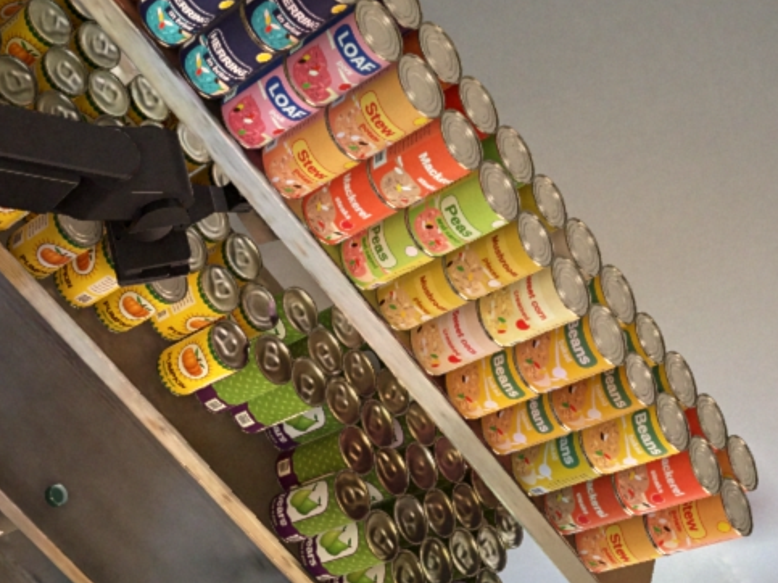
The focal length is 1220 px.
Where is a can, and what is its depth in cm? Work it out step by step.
Location: (442, 512)
Opposite edges: (430, 489), (445, 537)
Size in the image = √((445 - 430)² + (537 - 489)²) = 50 px
Actual size ≈ 5.6 cm
Distance from the camera = focal length × actual size / size in the image = 1220 × 5.6 / 50 = 136.6 cm
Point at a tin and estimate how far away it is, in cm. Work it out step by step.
Location: (405, 163)
Opposite edges: (373, 186), (475, 132)
Size in the image = √((475 - 373)² + (186 - 132)²) = 115 px
Actual size ≈ 9.1 cm
Distance from the camera = focal length × actual size / size in the image = 1220 × 9.1 / 115 = 96.5 cm
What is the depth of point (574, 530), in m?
1.147
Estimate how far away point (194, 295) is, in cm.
126.0
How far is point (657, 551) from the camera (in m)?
1.118
